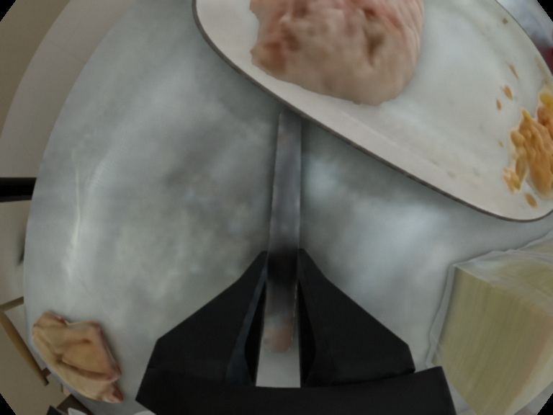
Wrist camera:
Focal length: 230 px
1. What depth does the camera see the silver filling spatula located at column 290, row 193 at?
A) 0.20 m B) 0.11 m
B
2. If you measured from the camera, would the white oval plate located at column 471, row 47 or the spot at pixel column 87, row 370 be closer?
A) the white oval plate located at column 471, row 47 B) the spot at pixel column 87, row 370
A
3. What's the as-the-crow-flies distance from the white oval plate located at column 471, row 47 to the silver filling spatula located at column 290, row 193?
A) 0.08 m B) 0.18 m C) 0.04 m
B
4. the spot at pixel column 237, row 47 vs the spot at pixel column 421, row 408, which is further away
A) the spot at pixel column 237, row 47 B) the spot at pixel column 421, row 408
A
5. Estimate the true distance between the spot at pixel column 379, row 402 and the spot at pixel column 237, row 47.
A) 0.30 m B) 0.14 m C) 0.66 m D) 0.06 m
B
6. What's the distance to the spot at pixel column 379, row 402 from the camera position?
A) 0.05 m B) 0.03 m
B
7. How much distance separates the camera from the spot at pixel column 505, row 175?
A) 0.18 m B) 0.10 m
B
